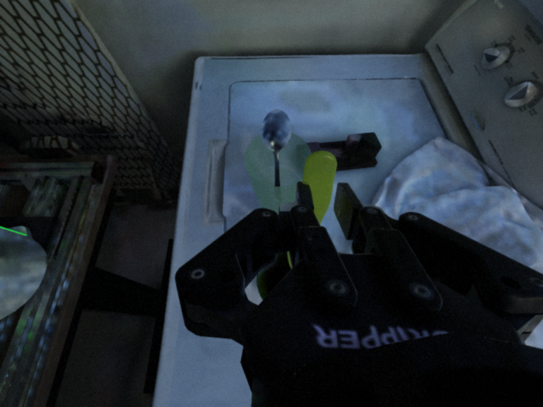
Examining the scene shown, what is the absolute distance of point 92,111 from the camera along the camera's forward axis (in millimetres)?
724

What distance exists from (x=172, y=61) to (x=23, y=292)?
60.3cm

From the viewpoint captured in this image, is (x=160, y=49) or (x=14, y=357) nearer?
(x=14, y=357)

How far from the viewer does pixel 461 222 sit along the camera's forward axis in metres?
0.35

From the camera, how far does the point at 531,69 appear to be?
0.41 metres

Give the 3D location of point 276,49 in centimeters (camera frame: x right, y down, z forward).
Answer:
(1.4, -40.3, 65.2)

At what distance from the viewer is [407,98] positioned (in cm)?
54.7

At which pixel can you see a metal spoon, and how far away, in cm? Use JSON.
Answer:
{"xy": [279, 128], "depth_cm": 29.6}

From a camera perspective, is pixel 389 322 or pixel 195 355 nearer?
pixel 389 322

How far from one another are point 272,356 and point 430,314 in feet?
0.15

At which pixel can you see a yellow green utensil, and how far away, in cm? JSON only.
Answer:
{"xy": [319, 160], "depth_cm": 14.7}

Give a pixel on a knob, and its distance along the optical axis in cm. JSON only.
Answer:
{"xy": [491, 55], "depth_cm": 44.5}

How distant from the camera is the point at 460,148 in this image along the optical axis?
46.7 cm

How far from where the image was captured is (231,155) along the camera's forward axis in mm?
473

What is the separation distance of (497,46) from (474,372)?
0.65 m

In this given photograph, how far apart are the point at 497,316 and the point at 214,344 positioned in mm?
337

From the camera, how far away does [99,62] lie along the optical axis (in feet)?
1.93

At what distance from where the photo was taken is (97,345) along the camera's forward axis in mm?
1122

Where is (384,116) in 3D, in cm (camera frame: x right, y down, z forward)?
(23.2, -17.8, 51.5)

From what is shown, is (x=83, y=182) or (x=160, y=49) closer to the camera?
(x=83, y=182)
